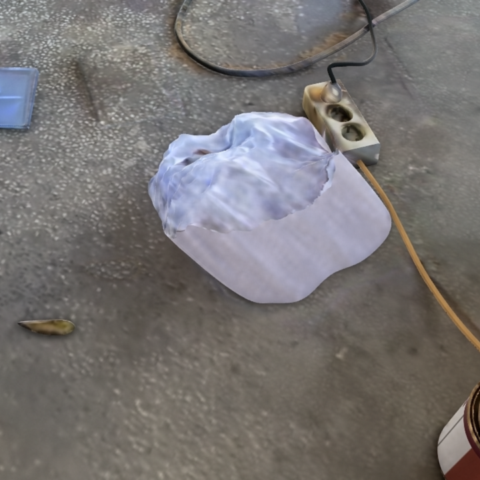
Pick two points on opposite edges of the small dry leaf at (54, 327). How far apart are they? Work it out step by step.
True span ≈ 6.8 cm
Endpoints: (22, 327), (75, 327)
Span in the image = 75 - 22 = 53 px
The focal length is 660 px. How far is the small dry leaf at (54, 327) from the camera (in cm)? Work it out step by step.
Distance from the camera = focal length · true span / span in the image = 660 · 6.8 / 53 = 84.7 cm
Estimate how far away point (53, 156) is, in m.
1.013
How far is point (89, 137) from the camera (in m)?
1.035
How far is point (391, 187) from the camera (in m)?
0.969
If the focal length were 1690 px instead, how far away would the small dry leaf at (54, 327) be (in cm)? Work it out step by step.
Distance from the camera = focal length · true span / span in the image = 1690 · 6.8 / 53 = 216.8 cm
